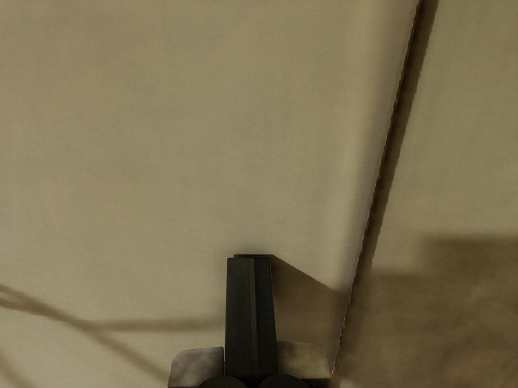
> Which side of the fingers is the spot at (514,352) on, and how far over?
right by 3.9 inches
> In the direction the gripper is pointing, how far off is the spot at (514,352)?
approximately 0.5 inches
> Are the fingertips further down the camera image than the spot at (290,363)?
no
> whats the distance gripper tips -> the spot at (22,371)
approximately 3.9 inches
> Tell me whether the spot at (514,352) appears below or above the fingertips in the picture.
below
